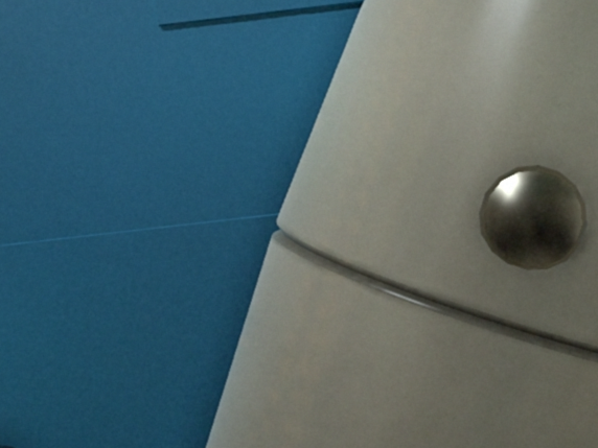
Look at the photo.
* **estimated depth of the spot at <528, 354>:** 94 millimeters.
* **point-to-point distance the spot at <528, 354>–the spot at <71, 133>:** 55 millimeters.
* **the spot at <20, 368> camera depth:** 134 millimeters.
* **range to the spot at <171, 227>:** 132 millimeters.
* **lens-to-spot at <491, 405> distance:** 94 millimeters.
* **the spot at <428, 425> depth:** 95 millimeters.
